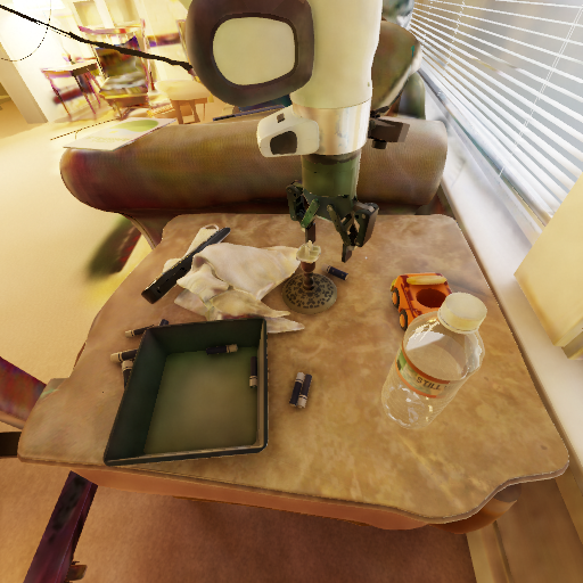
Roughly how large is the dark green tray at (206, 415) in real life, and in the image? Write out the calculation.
Real span ≈ 17.3 cm
Edge pixels: (121, 397), (267, 384)
Apparent span = √((267 - 121)² + (397 - 384)²) = 147 px
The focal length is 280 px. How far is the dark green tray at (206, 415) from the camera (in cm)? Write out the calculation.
Distance from the camera = focal length · real span / apparent span = 280 · 17.3 / 147 = 33.0 cm
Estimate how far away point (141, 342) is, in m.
0.387
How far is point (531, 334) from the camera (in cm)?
46.7
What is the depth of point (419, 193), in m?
0.627
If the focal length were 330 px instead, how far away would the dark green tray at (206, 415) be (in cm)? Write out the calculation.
Distance from the camera = focal length · real span / apparent span = 330 · 17.3 / 147 = 38.8 cm
